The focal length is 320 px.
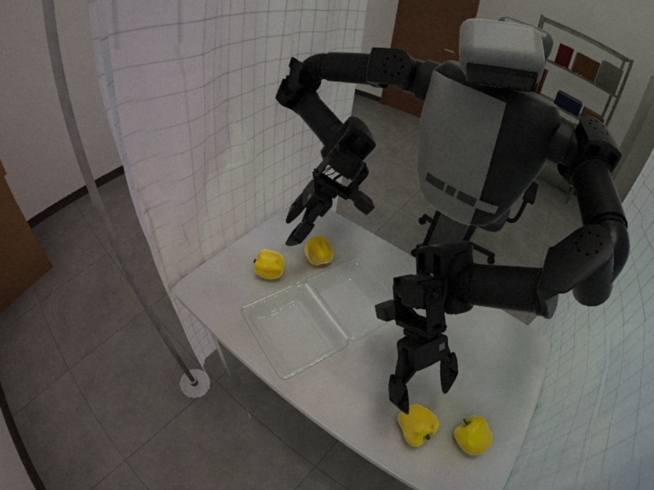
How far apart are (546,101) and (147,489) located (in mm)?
1839

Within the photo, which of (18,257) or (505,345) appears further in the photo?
(18,257)

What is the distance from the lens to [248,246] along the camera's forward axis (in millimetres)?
984

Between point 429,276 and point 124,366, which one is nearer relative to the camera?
point 429,276

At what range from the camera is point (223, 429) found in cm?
120.1

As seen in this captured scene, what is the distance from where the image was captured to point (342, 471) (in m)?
1.123

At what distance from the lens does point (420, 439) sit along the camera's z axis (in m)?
0.567

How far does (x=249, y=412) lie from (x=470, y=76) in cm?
144.4

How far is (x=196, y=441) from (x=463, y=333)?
3.832 ft

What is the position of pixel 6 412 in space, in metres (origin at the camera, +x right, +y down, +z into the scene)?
(-1.657, 0.865, 0.901)

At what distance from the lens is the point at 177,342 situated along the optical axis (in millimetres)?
1471

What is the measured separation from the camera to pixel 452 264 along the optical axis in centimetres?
53.3

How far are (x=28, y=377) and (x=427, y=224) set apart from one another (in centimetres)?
283.4

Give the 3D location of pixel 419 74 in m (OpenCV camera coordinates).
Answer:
(0.204, -0.377, 0.623)

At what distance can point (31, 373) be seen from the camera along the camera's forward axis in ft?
3.741

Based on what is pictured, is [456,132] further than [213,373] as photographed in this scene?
No

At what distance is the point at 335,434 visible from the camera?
2.008 ft

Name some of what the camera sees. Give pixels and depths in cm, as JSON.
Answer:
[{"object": "yellow pepper", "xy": [414, 433], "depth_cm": 57.1}]
